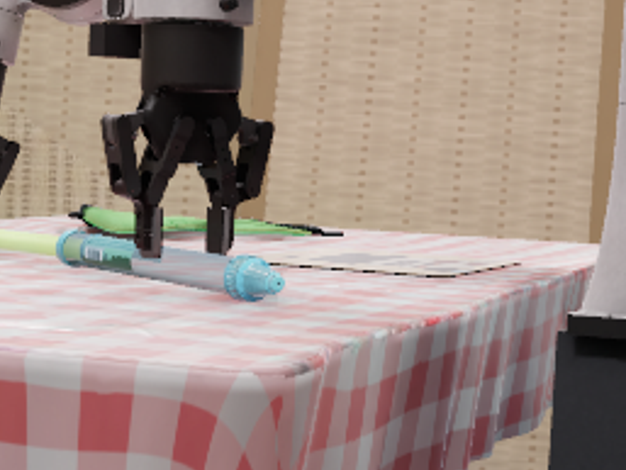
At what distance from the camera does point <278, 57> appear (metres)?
2.56
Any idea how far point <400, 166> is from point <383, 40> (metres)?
0.18
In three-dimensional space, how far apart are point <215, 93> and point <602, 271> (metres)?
0.31
